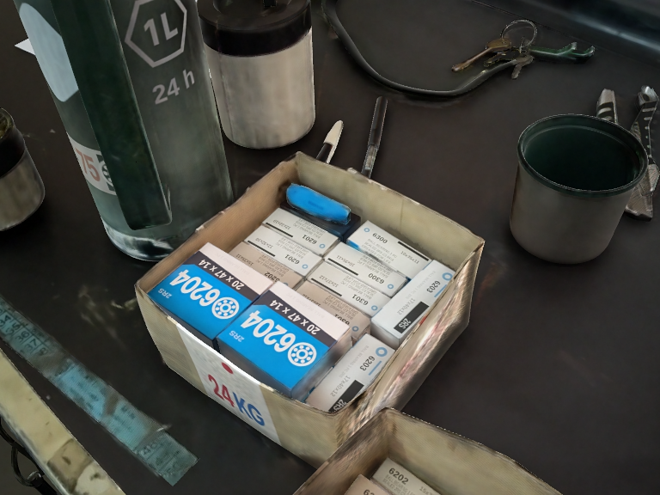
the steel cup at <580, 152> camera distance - 438 millimeters
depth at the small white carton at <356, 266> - 375 millimeters
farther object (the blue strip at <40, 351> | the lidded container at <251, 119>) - The lidded container
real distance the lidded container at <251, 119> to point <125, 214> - 175 millimeters
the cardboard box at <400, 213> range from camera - 380 millimeters
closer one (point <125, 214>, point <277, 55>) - Point <125, 214>
